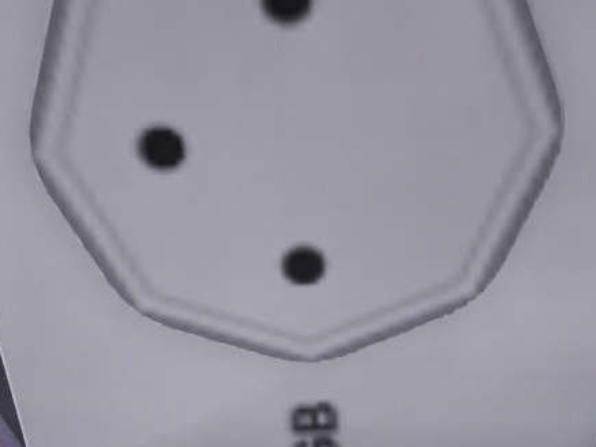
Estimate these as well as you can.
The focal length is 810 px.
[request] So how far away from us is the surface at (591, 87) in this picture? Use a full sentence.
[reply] In camera coordinates, the surface at (591, 87) has a depth of 0.084 m.
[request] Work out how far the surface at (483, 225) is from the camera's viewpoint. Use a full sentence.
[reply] Measured from the camera, the surface at (483, 225) is 0.090 m away.
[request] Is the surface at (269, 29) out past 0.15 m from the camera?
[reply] no
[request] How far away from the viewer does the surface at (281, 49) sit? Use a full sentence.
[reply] In this image, the depth of the surface at (281, 49) is roughly 0.082 m.
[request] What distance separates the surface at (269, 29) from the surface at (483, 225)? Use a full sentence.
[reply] Taking depth into account, the surface at (269, 29) and the surface at (483, 225) are 0.032 m apart.
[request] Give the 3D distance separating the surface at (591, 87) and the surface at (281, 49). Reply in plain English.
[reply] Straight-line distance, the surface at (591, 87) to the surface at (281, 49): 0.033 m.
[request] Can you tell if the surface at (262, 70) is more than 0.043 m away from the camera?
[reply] yes
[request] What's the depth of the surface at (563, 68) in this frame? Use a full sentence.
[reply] The camera's distance to the surface at (563, 68) comes out to 0.083 m.
